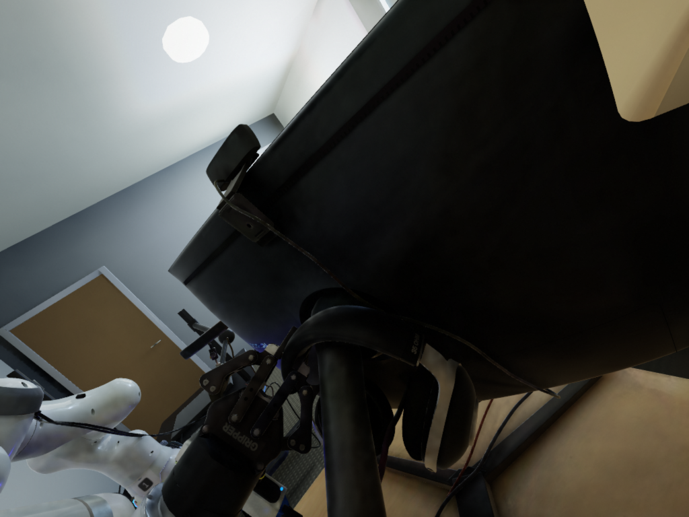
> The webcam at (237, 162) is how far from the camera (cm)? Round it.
29 centimeters
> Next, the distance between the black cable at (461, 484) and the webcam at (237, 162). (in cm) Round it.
53 centimeters
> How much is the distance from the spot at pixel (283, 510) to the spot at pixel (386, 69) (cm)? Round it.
45 centimeters
